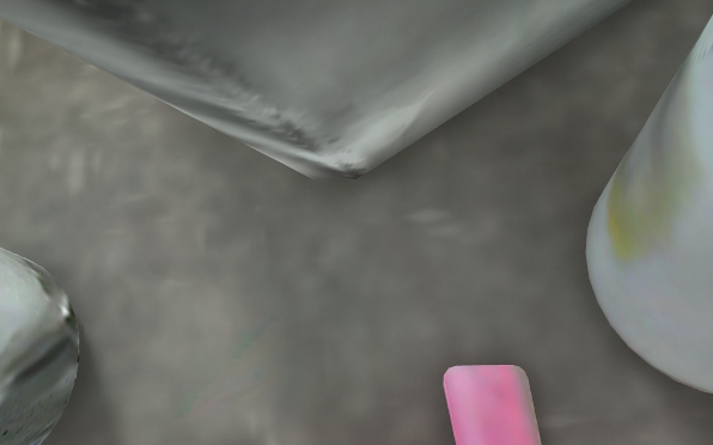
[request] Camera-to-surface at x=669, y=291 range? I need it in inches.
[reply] 4.8
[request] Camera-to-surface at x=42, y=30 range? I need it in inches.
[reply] 3.6
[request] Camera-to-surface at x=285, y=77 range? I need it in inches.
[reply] 4.9
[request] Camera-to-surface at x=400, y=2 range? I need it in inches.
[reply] 4.9
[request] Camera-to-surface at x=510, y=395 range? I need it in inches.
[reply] 6.9
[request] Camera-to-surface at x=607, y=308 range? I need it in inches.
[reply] 6.9
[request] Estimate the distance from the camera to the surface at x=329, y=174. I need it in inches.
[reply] 7.6
